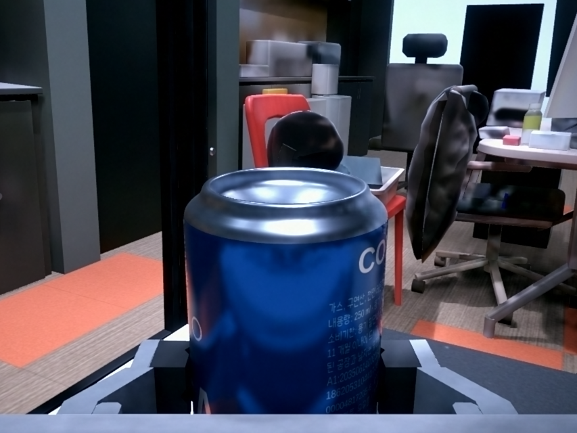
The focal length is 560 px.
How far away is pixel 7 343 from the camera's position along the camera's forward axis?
73.13 inches

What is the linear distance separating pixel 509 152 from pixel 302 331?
1822 millimetres

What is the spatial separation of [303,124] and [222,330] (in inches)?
72.05

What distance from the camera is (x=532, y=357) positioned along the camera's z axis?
190.5 cm

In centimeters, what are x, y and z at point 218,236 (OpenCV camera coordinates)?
(-1.6, 0.4, 12.4)

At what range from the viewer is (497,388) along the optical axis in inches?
16.59

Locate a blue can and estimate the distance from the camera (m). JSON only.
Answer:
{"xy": [310, 285], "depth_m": 0.122}

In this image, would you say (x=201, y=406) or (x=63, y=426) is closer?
(x=63, y=426)

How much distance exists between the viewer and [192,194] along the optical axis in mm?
490

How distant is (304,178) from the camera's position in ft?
0.524

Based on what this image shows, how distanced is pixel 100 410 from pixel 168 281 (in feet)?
1.309

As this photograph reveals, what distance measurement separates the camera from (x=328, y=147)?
189.4cm

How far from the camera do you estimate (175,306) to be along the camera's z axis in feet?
1.733

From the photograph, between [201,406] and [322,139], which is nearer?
[201,406]

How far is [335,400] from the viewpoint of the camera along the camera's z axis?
0.438 ft

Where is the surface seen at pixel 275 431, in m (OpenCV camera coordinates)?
(-0.002, 0.041, 0.106)

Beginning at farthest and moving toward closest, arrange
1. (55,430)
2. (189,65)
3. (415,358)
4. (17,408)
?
(17,408)
(189,65)
(415,358)
(55,430)

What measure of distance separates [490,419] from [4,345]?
2034mm
